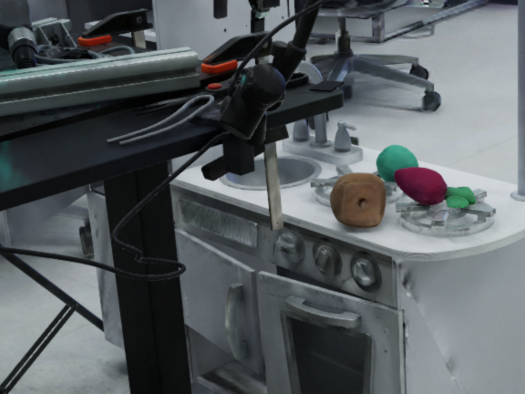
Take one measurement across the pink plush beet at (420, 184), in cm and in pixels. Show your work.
Actual size ~ 11.7 cm
Endpoints: (393, 173), (472, 205)
Apparent size = sqrt((472 - 393)**2 + (205 - 173)**2) = 85 px
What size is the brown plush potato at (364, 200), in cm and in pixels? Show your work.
Actual size ~ 7.7 cm
Endpoints: (330, 200), (386, 200)
Apparent size = 386 - 330 = 56 px
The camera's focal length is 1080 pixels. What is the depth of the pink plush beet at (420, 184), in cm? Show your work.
Distance = focal length * actual size / apparent size = 1080 * 11.7 / 85 = 148.7 cm
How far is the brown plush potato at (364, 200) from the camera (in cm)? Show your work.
Distance = focal length * actual size / apparent size = 1080 * 7.7 / 56 = 148.5 cm
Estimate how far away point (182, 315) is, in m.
1.421
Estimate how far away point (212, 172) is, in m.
1.276
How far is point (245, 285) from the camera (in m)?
1.623
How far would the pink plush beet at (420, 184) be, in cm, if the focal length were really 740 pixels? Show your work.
Distance = focal length * actual size / apparent size = 740 * 11.7 / 85 = 101.9 cm
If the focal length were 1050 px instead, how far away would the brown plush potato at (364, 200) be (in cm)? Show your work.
Distance = focal length * actual size / apparent size = 1050 * 7.7 / 56 = 144.4 cm
